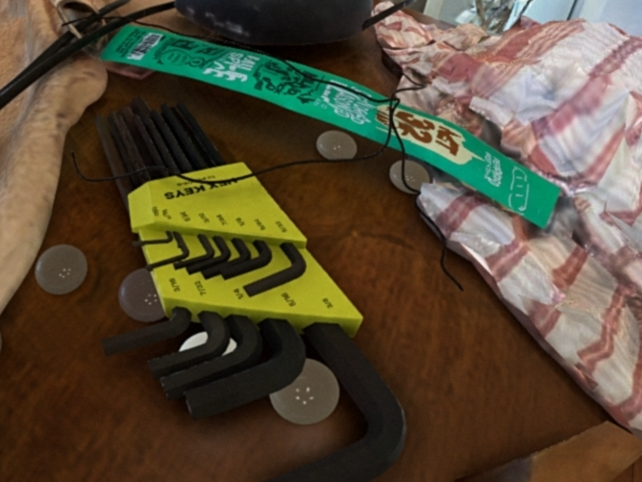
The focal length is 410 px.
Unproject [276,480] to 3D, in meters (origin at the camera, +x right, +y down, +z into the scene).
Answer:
(-0.009, 0.055, 0.081)

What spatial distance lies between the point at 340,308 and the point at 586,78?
169 millimetres

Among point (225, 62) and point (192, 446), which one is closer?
point (192, 446)

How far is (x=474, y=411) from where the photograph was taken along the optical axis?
4.71 inches

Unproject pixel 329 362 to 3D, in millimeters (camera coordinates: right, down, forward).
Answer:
(3, 33, 107)

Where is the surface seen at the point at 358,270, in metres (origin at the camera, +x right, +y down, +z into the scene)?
(0.013, 0.011, 0.147)

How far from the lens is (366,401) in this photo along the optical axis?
99 mm

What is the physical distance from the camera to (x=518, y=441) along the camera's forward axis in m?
0.115

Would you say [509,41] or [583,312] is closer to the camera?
[583,312]

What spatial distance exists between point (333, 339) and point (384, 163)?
0.108 m

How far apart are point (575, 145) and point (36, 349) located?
251 millimetres

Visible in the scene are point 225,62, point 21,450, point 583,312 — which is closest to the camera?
point 21,450

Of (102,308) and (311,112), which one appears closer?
(102,308)

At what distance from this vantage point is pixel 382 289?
0.473 ft

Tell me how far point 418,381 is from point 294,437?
0.043 metres

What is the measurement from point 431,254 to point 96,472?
13.9 centimetres

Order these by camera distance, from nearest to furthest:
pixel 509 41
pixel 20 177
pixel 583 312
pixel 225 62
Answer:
pixel 20 177, pixel 583 312, pixel 225 62, pixel 509 41

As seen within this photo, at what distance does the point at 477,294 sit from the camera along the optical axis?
0.151 metres

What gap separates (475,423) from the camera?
11.7 cm

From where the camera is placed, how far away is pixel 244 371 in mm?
97

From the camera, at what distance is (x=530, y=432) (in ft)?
0.384

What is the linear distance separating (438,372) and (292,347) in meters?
0.054

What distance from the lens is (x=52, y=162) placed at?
0.424 feet
